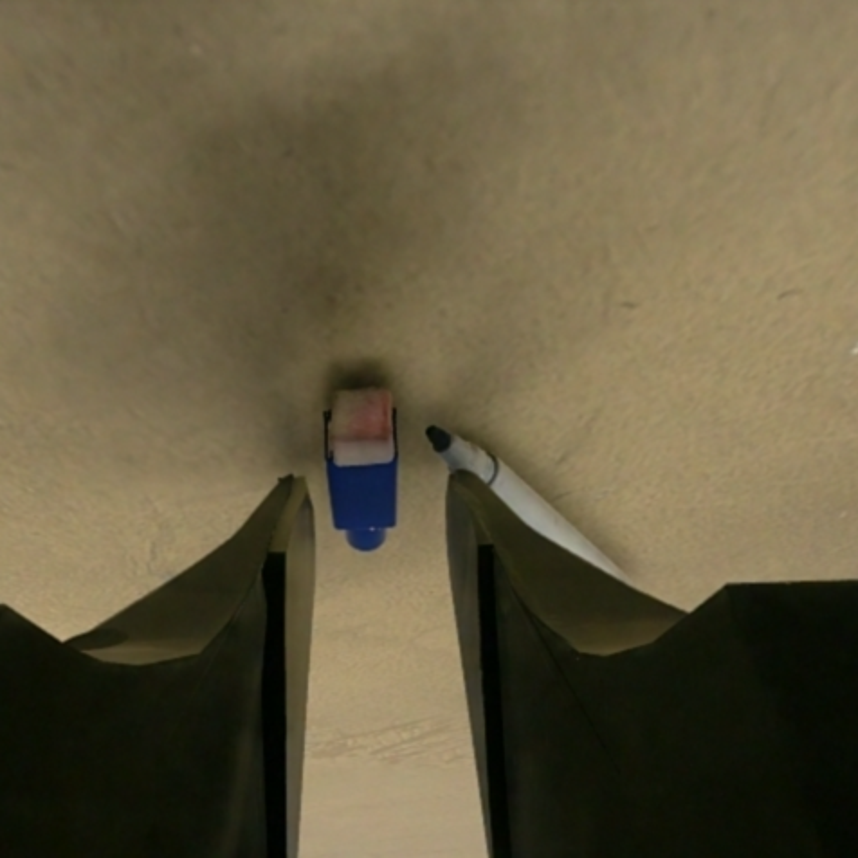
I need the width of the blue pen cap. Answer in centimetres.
1.2 centimetres.

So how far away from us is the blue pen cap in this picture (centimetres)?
15.0 centimetres.

